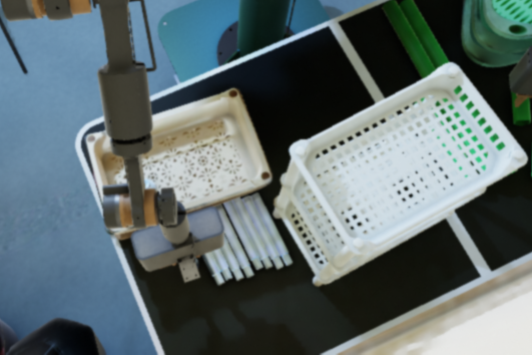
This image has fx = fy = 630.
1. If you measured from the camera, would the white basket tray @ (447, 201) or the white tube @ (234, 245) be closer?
the white basket tray
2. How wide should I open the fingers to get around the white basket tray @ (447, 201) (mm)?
roughly 174 millimeters
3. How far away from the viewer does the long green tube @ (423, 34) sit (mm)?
roughly 1284 millimeters
